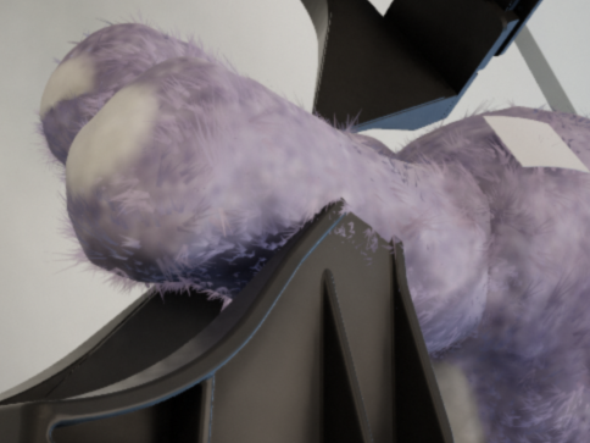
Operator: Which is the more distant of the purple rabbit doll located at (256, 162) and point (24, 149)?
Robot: Point (24, 149)
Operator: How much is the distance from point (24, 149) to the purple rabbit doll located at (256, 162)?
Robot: 0.316 m
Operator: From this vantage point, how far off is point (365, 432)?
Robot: 0.223 m
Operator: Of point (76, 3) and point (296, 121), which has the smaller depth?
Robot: Point (296, 121)
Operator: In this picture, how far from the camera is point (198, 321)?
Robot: 0.279 m
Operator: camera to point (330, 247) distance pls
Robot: 0.247 m
